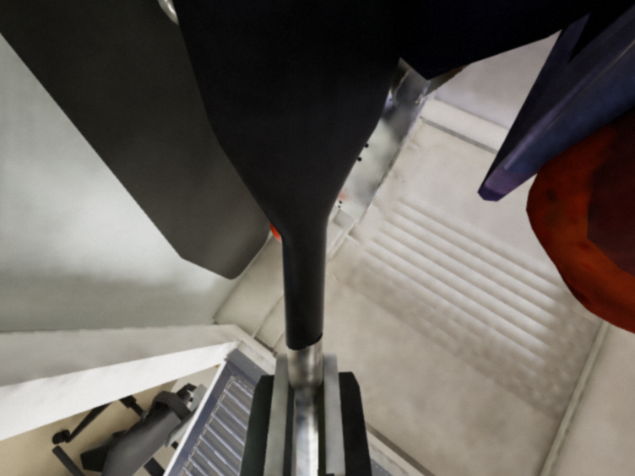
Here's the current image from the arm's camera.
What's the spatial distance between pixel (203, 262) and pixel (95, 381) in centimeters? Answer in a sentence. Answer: The distance separating pixel (203, 262) and pixel (95, 381) is roughly 8.9 cm.
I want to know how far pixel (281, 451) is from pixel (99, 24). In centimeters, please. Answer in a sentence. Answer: The vector from pixel (281, 451) to pixel (99, 24) has a length of 11.8 cm.
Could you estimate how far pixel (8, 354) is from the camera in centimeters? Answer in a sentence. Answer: From the lens, pixel (8, 354) is about 6.4 cm away.
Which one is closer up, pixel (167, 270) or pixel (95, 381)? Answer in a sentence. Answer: The nearer to the camera, of pixel (167, 270) and pixel (95, 381), is pixel (95, 381).
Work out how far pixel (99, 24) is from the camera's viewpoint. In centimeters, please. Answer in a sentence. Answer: The camera is separated from pixel (99, 24) by 6.8 cm.
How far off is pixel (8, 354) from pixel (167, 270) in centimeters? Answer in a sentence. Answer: The estimated distance from pixel (8, 354) to pixel (167, 270) is 7.8 cm.
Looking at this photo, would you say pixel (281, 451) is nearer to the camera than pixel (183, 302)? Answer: Yep.
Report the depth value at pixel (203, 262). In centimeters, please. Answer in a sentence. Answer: The depth of pixel (203, 262) is 16.5 cm.
